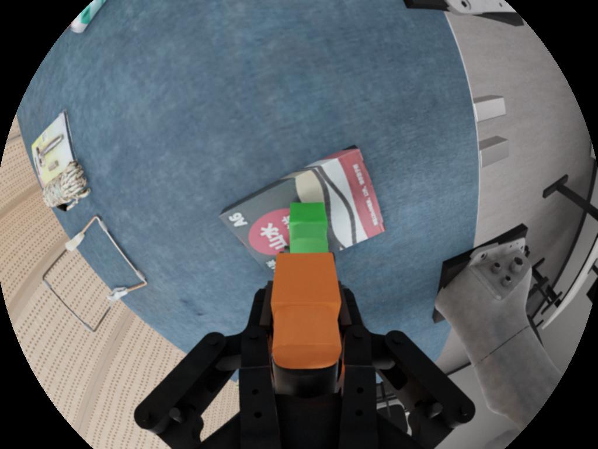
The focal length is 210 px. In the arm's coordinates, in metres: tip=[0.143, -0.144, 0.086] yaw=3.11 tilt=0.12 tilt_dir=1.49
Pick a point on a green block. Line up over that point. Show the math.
Green block: pixel (312, 227)
Going straight down, the gripper lands at: (303, 255)
Gap right in the image ≈ 0.006 m
Gap up in the image ≈ 0.016 m
Image right, in the arm's axes = (cos(yaw), sin(yaw)) = (cos(3.11), sin(3.11)) = (-1.000, 0.032)
Image up, in the arm's axes = (-sin(yaw), cos(yaw)) = (-0.032, -1.000)
Move = gap right × image right + gap up × image up = 0.006 × (-1.000, 0.032) + 0.016 × (-0.032, -1.000) = (-0.007, -0.016) m
Goal = tip + move = (0.143, -0.144) + (-0.007, -0.016) = (0.136, -0.160) m
Distance to move = √((-0.007)² + (-0.016)²) = 0.017 m
Lined up to begin with (within 0.02 m)? 0.017 < 0.02, so yes
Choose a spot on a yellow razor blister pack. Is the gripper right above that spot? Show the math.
Yellow razor blister pack: pixel (70, 157)
Going straight down, the gripper lands at: (303, 255)
Gap right in the image ≈ -0.346 m
Gap up in the image ≈ 0.100 m
Image right, in the arm's axes = (cos(yaw), sin(yaw)) = (cos(3.11), sin(3.11)) = (-1.000, 0.032)
Image up, in the arm's axes = (-sin(yaw), cos(yaw)) = (-0.032, -1.000)
Move = gap right × image right + gap up × image up = -0.346 × (-1.000, 0.032) + 0.100 × (-0.032, -1.000) = (0.343, -0.111) m
Goal = tip + move = (0.143, -0.144) + (0.343, -0.111) = (0.486, -0.255) m
Distance to move = √(0.343² + (-0.111)²) = 0.361 m
Lined up (within 0.02 m)? 0.361 ≥ 0.02, so no
